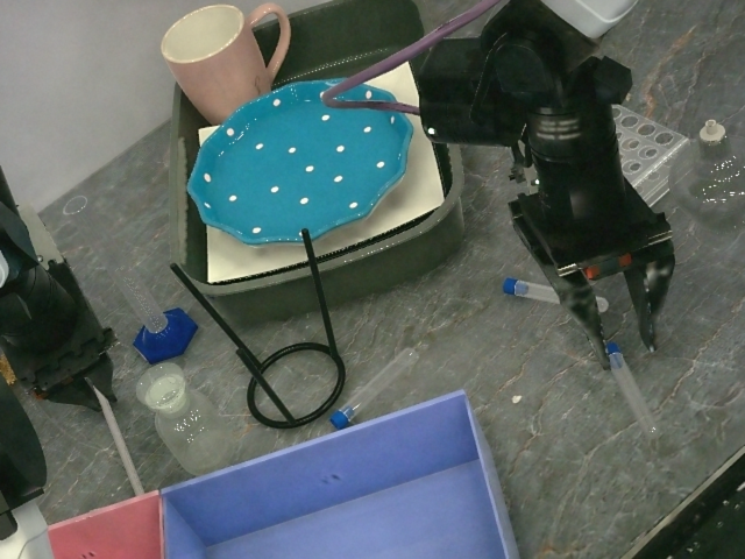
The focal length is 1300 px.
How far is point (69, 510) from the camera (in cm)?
102.2
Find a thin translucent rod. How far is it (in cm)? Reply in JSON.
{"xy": [104, 404], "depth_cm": 107.3}
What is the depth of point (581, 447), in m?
0.909
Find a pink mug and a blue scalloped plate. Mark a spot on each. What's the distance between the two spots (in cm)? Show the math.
Pink mug: pixel (217, 83), depth ≈ 119.1 cm
Blue scalloped plate: pixel (311, 162), depth ≈ 112.8 cm
Gap across the image ≈ 11.9 cm
Depth gap = 119.1 - 112.8 = 6.3 cm
Total distance = sqrt(gap across the image^2 + depth gap^2) = sqrt(11.9^2 + 6.3^2) = 13.5 cm
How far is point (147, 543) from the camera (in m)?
0.939
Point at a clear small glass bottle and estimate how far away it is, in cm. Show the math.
Location: (206, 441)
Opposite edges: (168, 448), (217, 413)
Apparent size = sqrt((217 - 168)^2 + (448 - 413)^2) = 60 px
Physical size ≈ 4.4 cm
Distance = focal length * physical size / apparent size = 1300 * 4.4 / 60 = 95.3 cm
